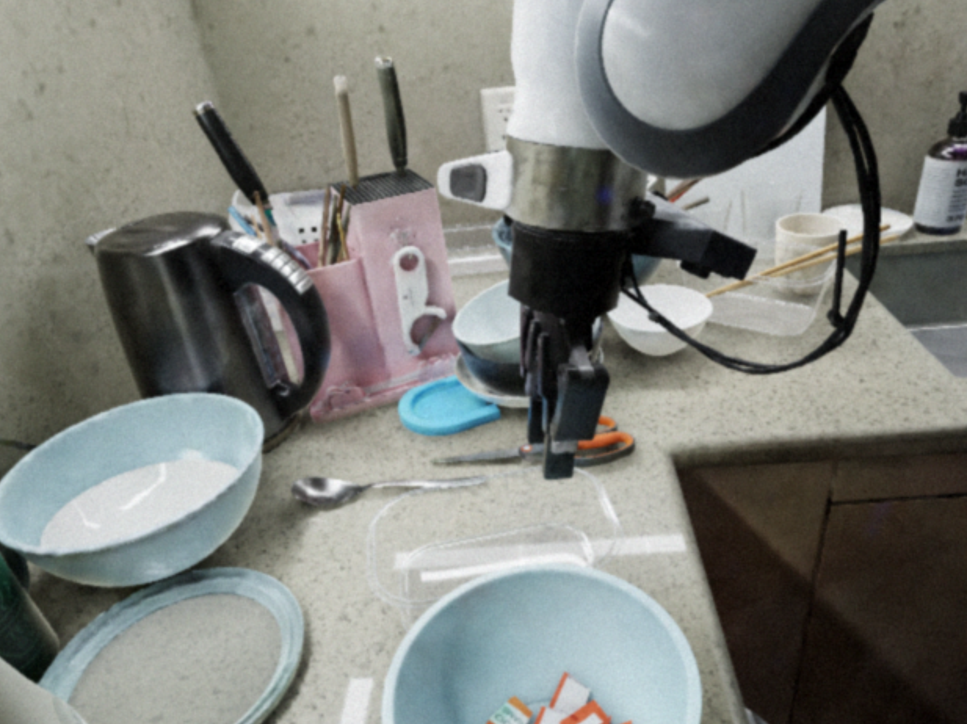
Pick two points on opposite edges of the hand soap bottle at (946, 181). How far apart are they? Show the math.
Actual size ≈ 14.8 cm
Edge pixels: (933, 234), (958, 136)
Apparent size = √((958 − 933)² + (234 − 136)²) = 101 px
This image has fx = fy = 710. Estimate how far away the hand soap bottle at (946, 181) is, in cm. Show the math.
Depth = focal length × actual size ÷ apparent size = 710 × 14.8 ÷ 101 = 104.0 cm
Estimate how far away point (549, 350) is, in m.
0.468
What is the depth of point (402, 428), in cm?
79.5
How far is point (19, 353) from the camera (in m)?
0.666
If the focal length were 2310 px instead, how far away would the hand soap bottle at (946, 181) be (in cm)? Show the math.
Depth = focal length × actual size ÷ apparent size = 2310 × 14.8 ÷ 101 = 338.5 cm
